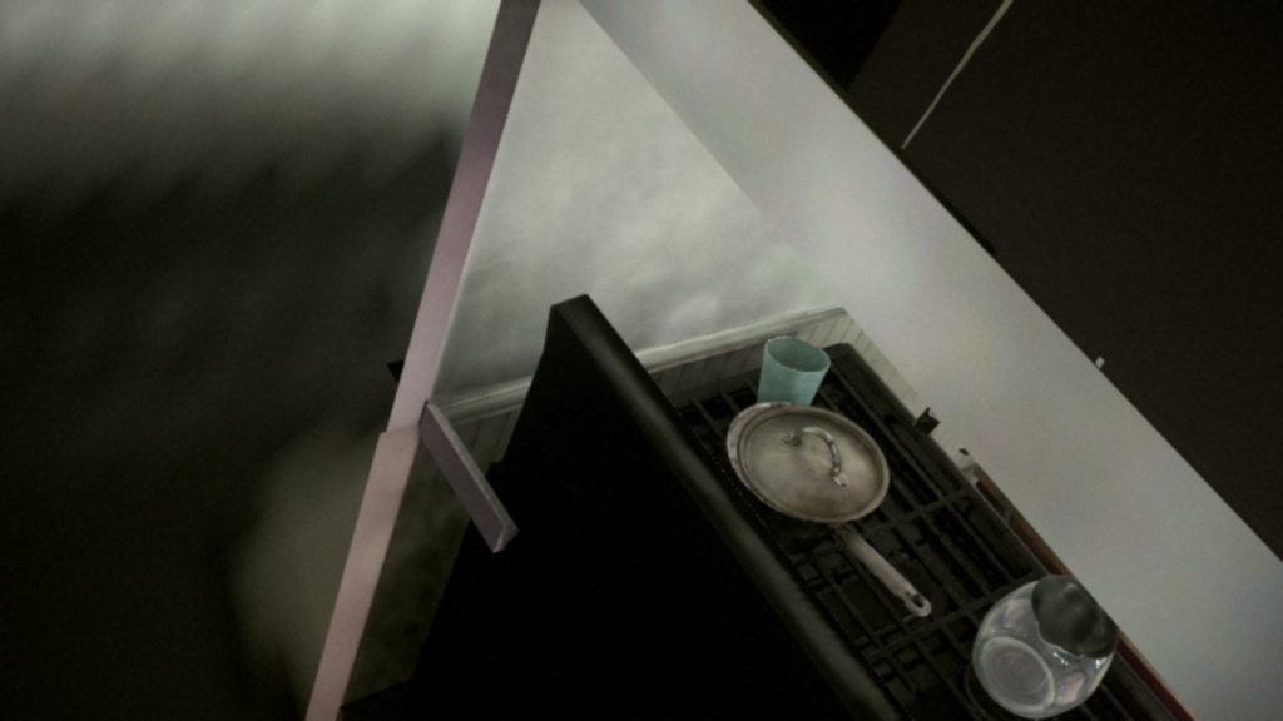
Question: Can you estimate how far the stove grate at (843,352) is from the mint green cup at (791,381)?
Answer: Around 0.3 m.

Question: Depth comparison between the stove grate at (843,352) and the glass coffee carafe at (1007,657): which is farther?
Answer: The stove grate.

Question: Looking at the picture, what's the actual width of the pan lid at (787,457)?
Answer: Around 0.2 m.

